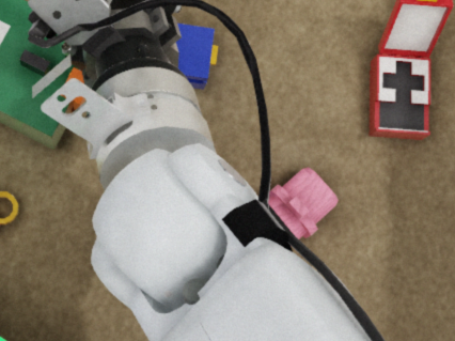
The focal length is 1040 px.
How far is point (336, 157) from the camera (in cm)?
87.2
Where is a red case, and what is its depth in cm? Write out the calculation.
Position in the image: (419, 21)
Edge pixels: (372, 59), (430, 70)
Size in the image = sqrt((430 - 372)^2 + (70 - 59)^2) = 59 px
Actual size: about 4.9 cm
Depth = focal length * actual size / size in the image = 1040 * 4.9 / 59 = 86.4 cm
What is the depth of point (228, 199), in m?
0.574
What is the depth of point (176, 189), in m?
0.573
